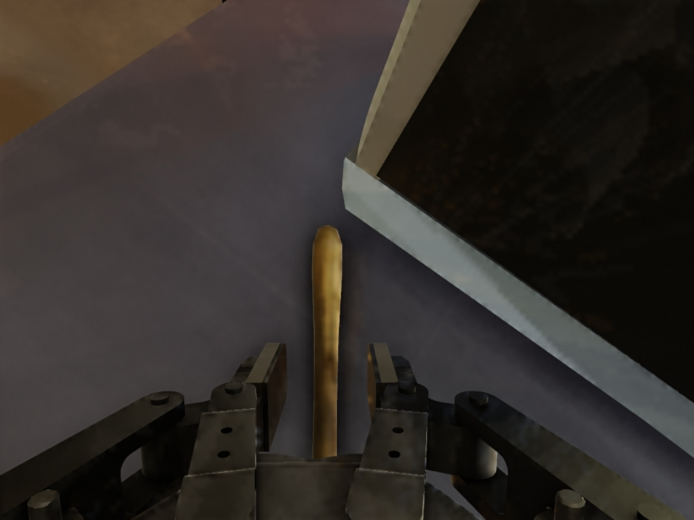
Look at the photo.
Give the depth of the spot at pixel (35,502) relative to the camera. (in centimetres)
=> 8.6
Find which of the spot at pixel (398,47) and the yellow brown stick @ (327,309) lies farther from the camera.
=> yellow brown stick @ (327,309)
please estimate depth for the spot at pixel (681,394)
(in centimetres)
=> 16.6
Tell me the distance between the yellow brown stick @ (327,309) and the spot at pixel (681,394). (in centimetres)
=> 13.2
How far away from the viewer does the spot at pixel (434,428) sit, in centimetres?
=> 12.4
